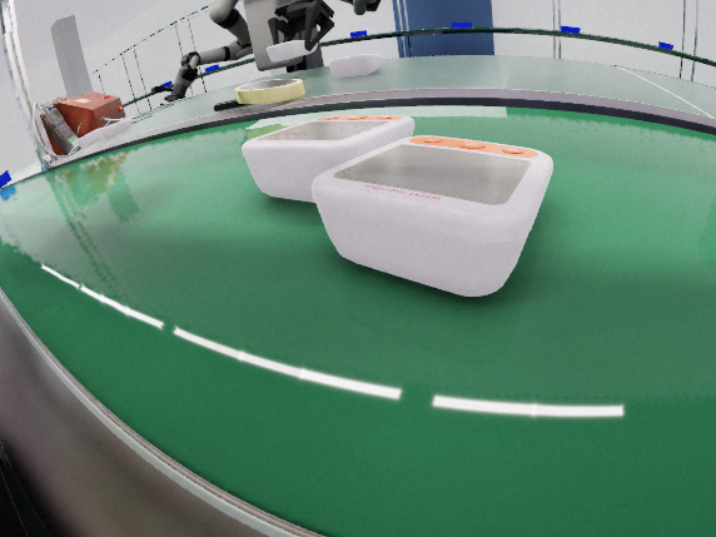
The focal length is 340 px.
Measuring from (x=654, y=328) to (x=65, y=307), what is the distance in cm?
24.6

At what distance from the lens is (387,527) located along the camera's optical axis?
5.4 cm

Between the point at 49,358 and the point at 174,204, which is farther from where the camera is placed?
the point at 174,204

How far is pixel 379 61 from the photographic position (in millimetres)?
444

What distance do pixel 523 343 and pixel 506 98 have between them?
0.243m

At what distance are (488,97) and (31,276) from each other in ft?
1.295

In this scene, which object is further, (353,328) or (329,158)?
(329,158)

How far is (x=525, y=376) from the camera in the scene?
0.241 feet

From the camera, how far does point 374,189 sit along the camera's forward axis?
0.299ft

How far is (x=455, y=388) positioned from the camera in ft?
0.249

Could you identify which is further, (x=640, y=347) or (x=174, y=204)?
(x=174, y=204)

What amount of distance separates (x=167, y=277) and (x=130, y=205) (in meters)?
0.132

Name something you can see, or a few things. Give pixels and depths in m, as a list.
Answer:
- yellow tape roll (284, 86): 0.340 m

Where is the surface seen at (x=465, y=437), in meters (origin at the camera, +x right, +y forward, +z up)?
(0.023, 0.066, -0.038)

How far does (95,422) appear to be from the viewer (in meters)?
0.074

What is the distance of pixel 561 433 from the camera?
6.0 cm

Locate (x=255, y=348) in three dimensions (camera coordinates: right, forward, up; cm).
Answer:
(-3.1, 9.7, -2.4)

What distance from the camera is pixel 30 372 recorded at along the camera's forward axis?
9.1cm
